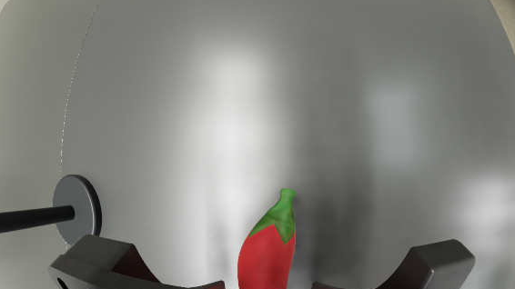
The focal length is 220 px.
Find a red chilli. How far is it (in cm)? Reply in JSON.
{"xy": [275, 238], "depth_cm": 12.8}
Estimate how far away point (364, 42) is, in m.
0.167
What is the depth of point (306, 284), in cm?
15.3
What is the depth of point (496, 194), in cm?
16.3
